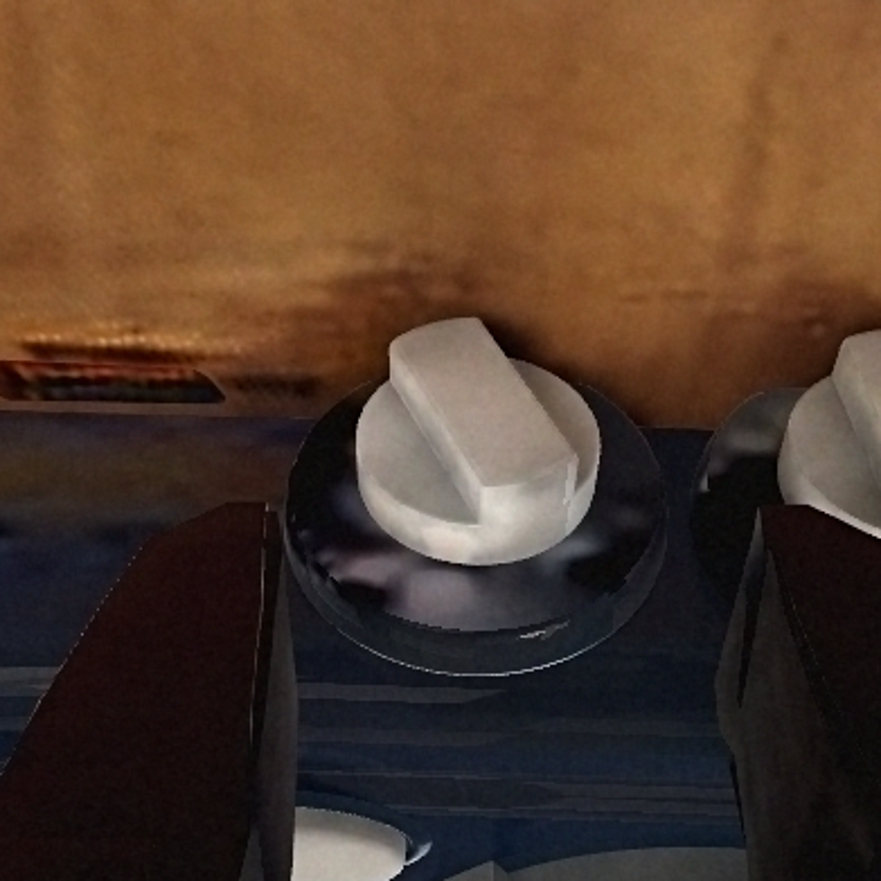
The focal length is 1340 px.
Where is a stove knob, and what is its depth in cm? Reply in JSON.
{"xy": [435, 483], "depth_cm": 14.3}
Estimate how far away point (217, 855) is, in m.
0.084
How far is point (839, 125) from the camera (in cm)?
13.7
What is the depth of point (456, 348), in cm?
14.9
